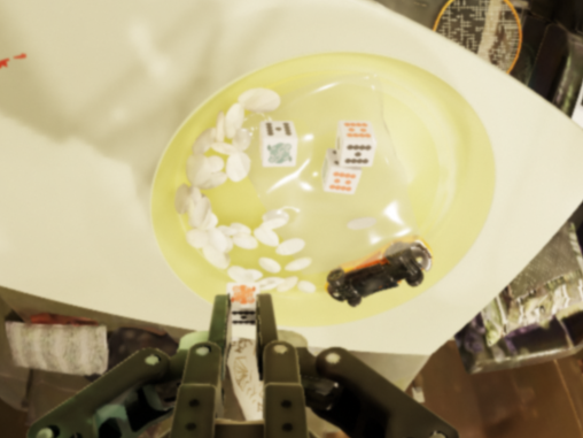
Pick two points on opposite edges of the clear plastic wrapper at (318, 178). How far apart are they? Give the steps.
True span ≈ 7.0 cm
Edge pixels: (258, 195), (397, 157)
Span in pixels = sqrt((397 - 258)^2 + (195 - 157)^2) = 144 px
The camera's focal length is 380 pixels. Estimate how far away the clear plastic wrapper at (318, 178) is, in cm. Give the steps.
Depth = focal length * true span / span in pixels = 380 * 7.0 / 144 = 18.5 cm
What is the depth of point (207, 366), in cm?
12.3
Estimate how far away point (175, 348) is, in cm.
173.3
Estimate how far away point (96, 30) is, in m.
0.143
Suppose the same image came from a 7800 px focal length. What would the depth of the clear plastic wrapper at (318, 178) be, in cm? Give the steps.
Depth = focal length * true span / span in pixels = 7800 * 7.0 / 144 = 379.2 cm
